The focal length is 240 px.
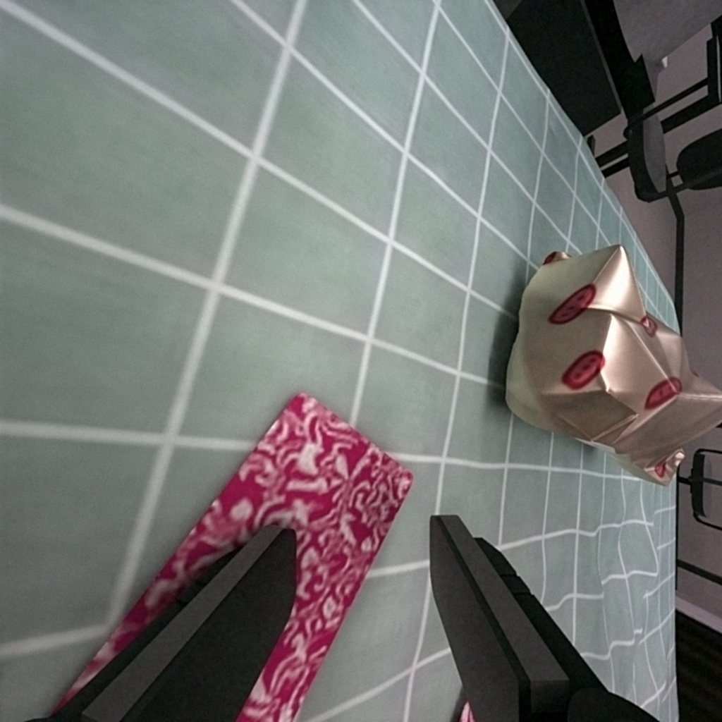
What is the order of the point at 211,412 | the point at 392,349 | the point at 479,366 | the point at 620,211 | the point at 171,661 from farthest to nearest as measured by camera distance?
the point at 620,211 → the point at 479,366 → the point at 392,349 → the point at 211,412 → the point at 171,661

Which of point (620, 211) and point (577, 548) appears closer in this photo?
point (577, 548)

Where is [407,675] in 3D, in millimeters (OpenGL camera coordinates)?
(18, -119, -91)

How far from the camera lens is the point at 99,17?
0.173 feet

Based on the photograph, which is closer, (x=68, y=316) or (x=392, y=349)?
(x=68, y=316)

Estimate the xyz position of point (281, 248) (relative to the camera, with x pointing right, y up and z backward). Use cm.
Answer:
(-2.3, 3.3, -7.1)

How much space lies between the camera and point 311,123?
0.250 feet

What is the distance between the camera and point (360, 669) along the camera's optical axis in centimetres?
8.0

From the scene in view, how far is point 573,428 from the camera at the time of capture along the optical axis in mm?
90

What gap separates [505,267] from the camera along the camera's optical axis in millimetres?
129

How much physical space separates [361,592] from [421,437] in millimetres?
55

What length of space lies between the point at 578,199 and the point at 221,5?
230 millimetres

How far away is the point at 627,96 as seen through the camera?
236 millimetres

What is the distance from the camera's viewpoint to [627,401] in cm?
9.0

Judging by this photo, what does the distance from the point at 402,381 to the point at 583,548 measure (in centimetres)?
19.9

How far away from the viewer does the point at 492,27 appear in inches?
5.01

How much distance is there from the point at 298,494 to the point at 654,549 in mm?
351

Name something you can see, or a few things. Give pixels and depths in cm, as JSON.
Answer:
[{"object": "gold foil bag", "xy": [582, 359], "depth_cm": 9.4}]
